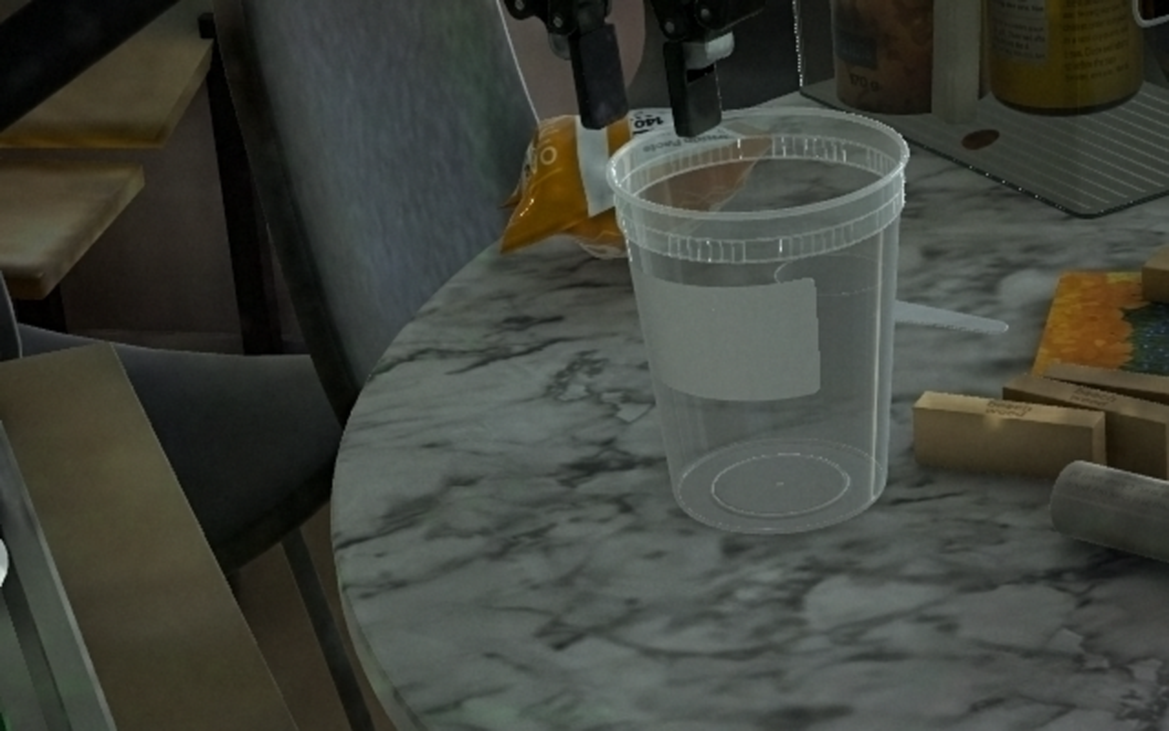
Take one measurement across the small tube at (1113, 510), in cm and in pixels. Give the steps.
Actual size ≈ 2.8 cm
Edges: (1105, 546), (1123, 471)
Apparent size = √((1123 - 1105)² + (546 - 471)²) = 77 px
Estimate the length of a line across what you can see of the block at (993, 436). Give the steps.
Actual size ≈ 7.6 cm
Edges: (913, 427), (1104, 449)
Apparent size = √((1104 - 913)² + (449 - 427)²) = 192 px
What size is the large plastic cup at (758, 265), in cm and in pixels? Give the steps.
Actual size ≈ 16.8 cm
Edges: (758, 108), (758, 533)
Apparent size = 533 - 108 = 425 px
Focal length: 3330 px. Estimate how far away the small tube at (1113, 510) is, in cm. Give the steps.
Distance from the camera = focal length × actual size / apparent size = 3330 × 2.8 / 77 = 121.1 cm
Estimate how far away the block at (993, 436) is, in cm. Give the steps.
Distance from the camera = focal length × actual size / apparent size = 3330 × 7.6 / 192 = 131.8 cm
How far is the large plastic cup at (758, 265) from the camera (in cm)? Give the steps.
Distance from the camera = focal length × actual size / apparent size = 3330 × 16.8 / 425 = 131.6 cm
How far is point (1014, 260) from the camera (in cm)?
149.5
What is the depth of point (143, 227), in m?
3.16
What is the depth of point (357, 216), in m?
2.01
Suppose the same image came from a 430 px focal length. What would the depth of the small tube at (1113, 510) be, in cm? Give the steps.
Distance from the camera = focal length × actual size / apparent size = 430 × 2.8 / 77 = 15.6 cm
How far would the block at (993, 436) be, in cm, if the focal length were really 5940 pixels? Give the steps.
Distance from the camera = focal length × actual size / apparent size = 5940 × 7.6 / 192 = 235.1 cm
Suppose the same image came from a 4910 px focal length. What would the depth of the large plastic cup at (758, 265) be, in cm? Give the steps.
Distance from the camera = focal length × actual size / apparent size = 4910 × 16.8 / 425 = 194.1 cm
